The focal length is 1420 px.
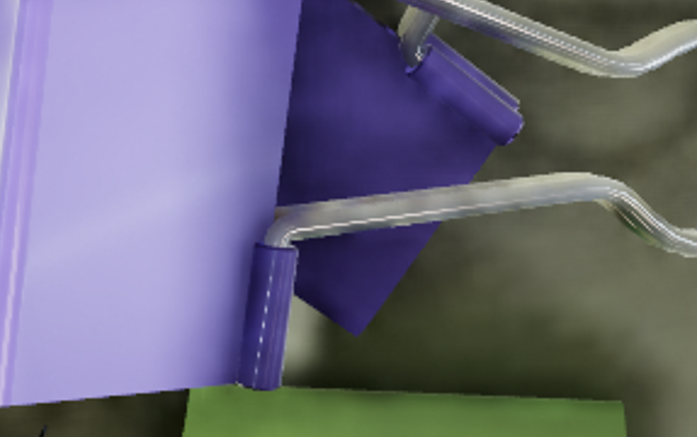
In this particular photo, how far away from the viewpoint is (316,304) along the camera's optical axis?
0.286 ft

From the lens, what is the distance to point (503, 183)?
3.27 inches

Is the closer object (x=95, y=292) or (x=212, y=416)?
(x=95, y=292)

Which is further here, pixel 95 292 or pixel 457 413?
pixel 457 413

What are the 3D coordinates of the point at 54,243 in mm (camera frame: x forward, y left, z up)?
(67, 14, -1)

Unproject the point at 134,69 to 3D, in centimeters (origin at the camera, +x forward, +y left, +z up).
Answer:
(6.8, 1.0, 0.7)

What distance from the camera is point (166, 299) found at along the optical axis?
0.072 m

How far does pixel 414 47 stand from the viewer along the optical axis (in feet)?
0.275

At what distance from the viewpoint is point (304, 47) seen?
0.084 m

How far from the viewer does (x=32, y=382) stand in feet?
0.221

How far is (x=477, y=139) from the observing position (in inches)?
3.44

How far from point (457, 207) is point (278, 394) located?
0.104ft

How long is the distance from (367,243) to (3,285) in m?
0.027

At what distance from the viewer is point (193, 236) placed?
0.073 m

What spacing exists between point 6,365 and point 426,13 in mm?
32
